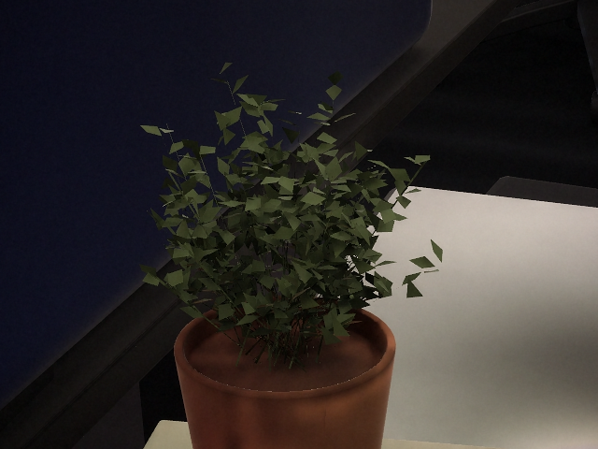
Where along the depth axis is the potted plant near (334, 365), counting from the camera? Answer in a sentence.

The camera is separated from the potted plant near (334, 365) by 16.5 inches.

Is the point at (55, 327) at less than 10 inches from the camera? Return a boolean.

False

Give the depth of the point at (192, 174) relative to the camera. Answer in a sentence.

In camera coordinates, the point at (192, 174) has a depth of 16.0 inches.

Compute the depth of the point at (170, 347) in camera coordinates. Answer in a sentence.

In this image, the depth of the point at (170, 347) is roughly 23.0 inches.

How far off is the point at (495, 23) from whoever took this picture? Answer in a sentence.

The distance from the camera to the point at (495, 23) is 36.7 inches.

